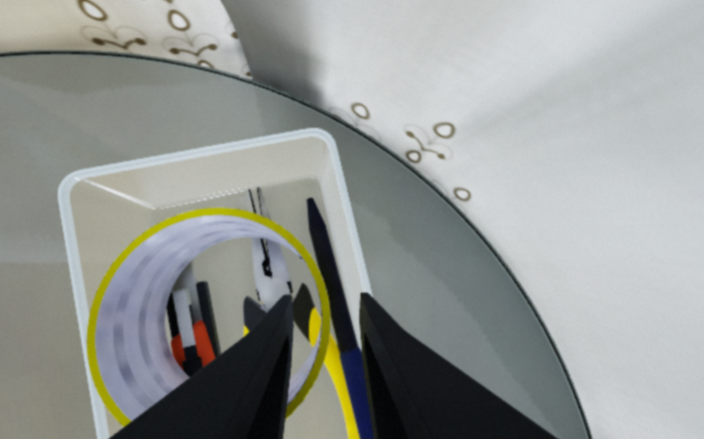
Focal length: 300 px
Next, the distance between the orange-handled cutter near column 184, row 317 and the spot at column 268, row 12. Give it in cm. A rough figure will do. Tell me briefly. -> Straight line: 14 centimetres.
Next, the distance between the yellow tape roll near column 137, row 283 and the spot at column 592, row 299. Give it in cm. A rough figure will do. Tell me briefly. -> Straight line: 21 centimetres.
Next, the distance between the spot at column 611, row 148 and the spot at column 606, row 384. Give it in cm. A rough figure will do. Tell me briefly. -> Straight line: 15 centimetres.
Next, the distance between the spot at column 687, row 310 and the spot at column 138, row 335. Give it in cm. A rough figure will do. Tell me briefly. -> Straight line: 21 centimetres.
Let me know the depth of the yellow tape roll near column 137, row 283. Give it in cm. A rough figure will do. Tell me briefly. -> Close to 12 centimetres.
